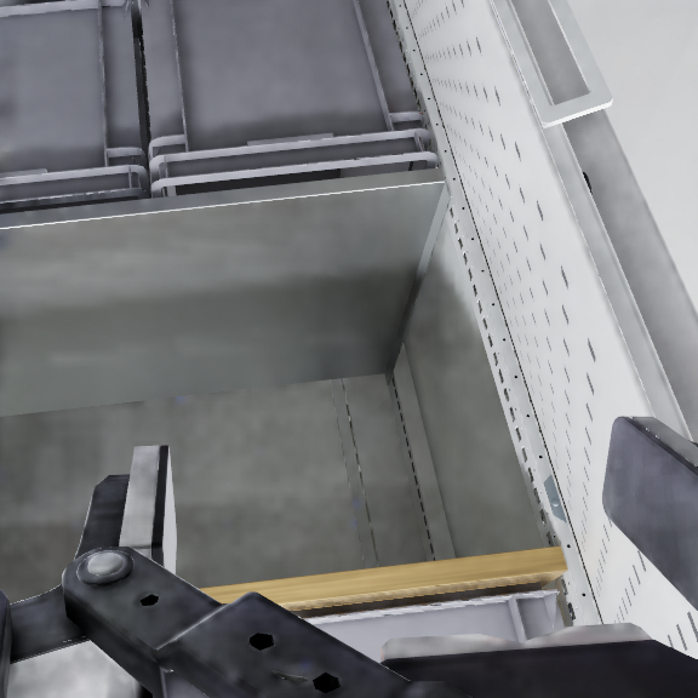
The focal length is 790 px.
How far apart are the jaw tips and the surface at (x=539, y=293)? A rough figure will do.

Approx. 14 in.

Could you estimate how far the surface at (x=487, y=152) is from the fingertips of the gripper? A rough figure will do.

Approx. 17 in.

Determine how far the end effector tips are from the surface at (x=566, y=349). A rough figure will do.

Approx. 12 in.

